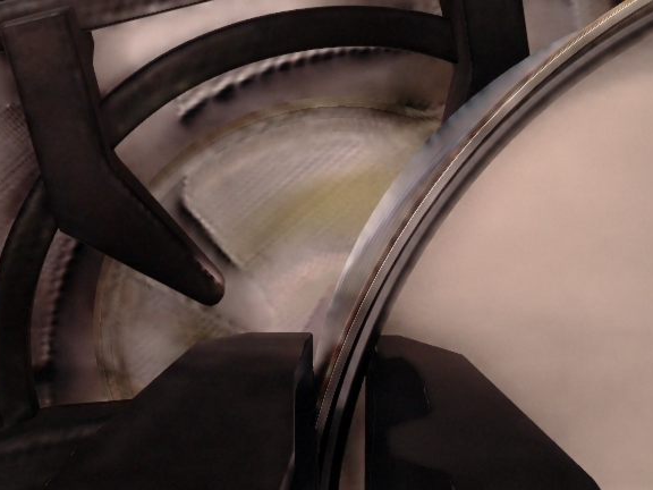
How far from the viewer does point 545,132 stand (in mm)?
97

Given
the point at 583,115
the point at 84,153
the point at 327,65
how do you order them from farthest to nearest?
1. the point at 327,65
2. the point at 84,153
3. the point at 583,115

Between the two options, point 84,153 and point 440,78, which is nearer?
point 84,153

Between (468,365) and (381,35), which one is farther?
(381,35)

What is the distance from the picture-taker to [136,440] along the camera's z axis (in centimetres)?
6.1

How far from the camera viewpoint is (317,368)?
0.291 feet

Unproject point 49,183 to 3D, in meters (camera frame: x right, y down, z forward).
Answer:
(-0.040, -0.009, 0.132)

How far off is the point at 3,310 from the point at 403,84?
7.4cm

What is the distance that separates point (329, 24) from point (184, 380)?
79mm

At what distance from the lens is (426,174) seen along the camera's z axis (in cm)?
8.0

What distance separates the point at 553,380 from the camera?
0.340ft

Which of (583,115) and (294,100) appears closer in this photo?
(583,115)

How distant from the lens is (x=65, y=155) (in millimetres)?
132

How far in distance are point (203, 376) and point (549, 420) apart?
48 mm

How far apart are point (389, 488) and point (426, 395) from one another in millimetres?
17

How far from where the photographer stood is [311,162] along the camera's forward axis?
150 mm

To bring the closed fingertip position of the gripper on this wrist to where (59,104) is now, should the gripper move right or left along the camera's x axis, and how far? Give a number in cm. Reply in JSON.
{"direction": "left", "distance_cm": 3.8}

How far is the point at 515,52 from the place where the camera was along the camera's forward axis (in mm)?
137

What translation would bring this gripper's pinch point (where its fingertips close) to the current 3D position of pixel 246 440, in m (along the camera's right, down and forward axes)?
(-0.006, -0.007, -0.030)

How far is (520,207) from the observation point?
99mm

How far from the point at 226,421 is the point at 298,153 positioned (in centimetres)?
8.9

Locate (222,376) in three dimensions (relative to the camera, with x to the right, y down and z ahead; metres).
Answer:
(-0.008, 0.010, 0.073)

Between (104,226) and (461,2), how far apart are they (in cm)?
6.2

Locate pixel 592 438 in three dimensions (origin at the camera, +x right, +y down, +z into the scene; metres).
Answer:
(0.031, 0.022, 0.106)

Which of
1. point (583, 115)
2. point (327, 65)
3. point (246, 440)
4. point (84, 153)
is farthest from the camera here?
point (327, 65)

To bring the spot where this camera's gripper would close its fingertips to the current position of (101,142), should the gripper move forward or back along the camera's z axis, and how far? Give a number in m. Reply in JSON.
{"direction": "forward", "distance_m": 0.041}

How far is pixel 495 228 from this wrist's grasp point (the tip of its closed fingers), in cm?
2.9
